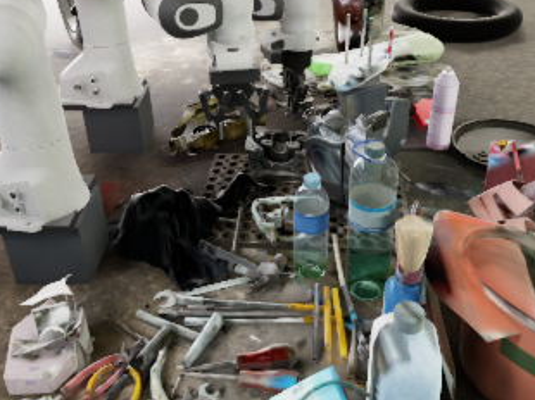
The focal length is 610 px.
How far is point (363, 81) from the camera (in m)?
1.23
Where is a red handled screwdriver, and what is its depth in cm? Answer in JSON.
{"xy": [282, 354], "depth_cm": 94.0}
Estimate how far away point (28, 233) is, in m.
1.07
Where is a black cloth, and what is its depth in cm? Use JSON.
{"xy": [180, 225], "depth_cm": 118.1}
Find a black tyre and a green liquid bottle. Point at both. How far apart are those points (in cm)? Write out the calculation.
Black tyre: pixel (497, 28), depth ≈ 218.6 cm
Green liquid bottle: pixel (373, 216), depth ≈ 98.7 cm
Offset in the image plane ≈ 84.0 cm
Depth offset = 218.6 - 98.7 = 119.9 cm
Distance = √(offset in the image plane² + depth offset²) = √(84.0² + 119.9²) = 146.4 cm
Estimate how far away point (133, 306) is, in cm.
109.3
